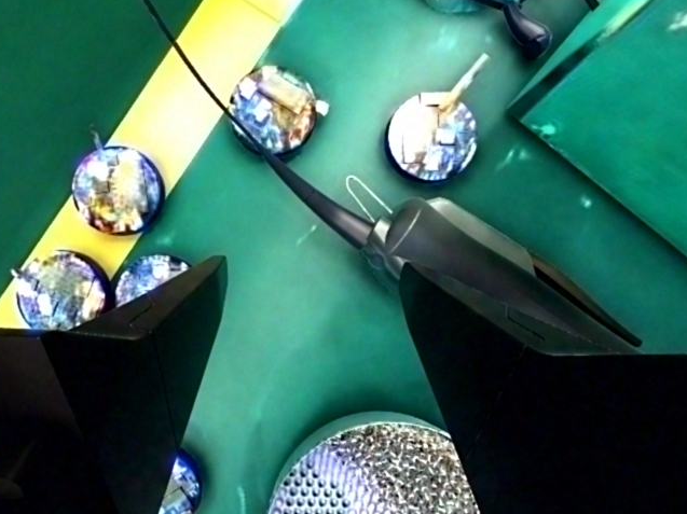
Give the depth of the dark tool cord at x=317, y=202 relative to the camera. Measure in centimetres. 14.7
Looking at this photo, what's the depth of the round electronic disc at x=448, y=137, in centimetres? 18.3
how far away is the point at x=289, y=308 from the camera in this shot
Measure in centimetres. 17.1
